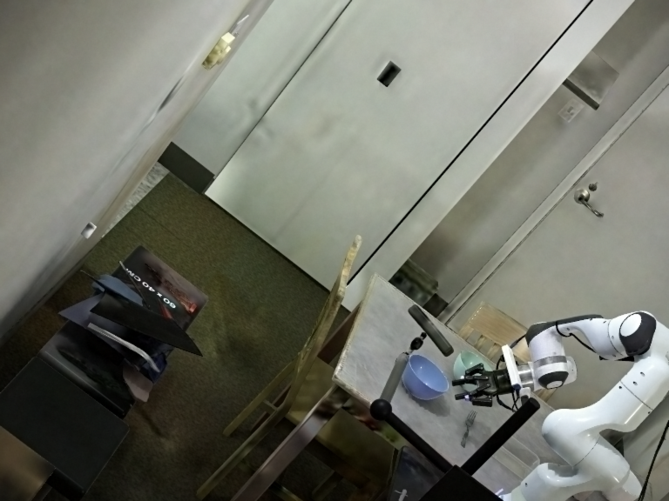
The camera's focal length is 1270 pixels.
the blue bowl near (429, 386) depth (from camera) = 3.82 m
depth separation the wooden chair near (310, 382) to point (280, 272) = 1.45 m
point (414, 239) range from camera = 5.47 m
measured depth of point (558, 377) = 3.57 m
